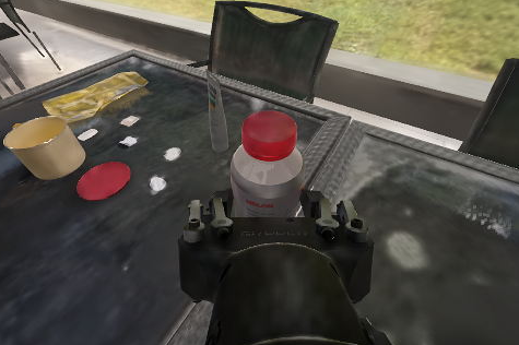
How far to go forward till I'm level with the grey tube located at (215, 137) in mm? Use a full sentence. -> Counting only the direction the gripper points, the grey tube located at (215, 137) is ahead of the jaw tips by 246 millimeters.
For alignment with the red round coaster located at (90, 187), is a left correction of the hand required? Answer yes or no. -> Yes
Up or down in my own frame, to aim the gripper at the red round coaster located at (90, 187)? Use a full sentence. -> In gripper coordinates, the vertical direction toward the red round coaster located at (90, 187) is down.
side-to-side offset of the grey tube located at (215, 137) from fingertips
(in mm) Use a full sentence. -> Laterally, the grey tube located at (215, 137) lies away from the gripper tips by 87 millimeters left.
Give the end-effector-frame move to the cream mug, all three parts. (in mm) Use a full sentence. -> The hand-frame displacement from the fingertips to the cream mug is 362 millimeters left, 16 millimeters up and 170 millimeters forward.
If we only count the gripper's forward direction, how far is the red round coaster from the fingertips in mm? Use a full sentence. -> The along-axis distance from the fingertips to the red round coaster works out to 191 millimeters.
